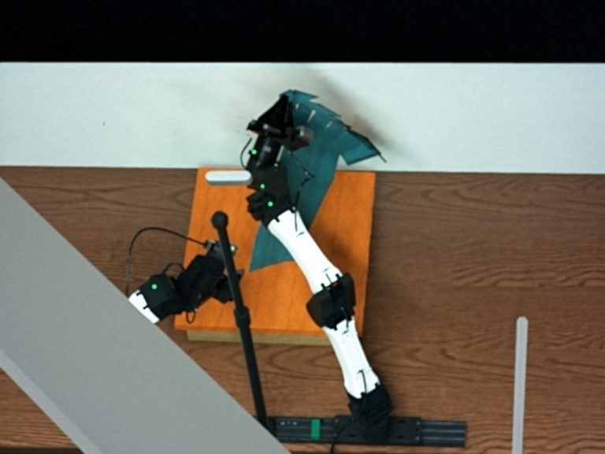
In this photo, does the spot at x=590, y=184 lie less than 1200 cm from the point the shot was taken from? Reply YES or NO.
YES.
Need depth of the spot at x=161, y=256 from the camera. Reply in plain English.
From where the picture was taken, the spot at x=161, y=256 is about 487 cm away.
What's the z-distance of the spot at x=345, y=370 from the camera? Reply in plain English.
The spot at x=345, y=370 appears at a camera distance of 437 cm.
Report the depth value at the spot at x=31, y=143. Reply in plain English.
The depth at the spot at x=31, y=143 is 500 cm.
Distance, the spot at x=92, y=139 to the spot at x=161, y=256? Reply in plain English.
The spot at x=92, y=139 and the spot at x=161, y=256 sit about 35 cm from each other.
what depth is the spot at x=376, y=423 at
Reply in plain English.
The depth of the spot at x=376, y=423 is 444 cm.
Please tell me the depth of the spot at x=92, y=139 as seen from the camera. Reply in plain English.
The distance between the lens and the spot at x=92, y=139 is 497 cm.
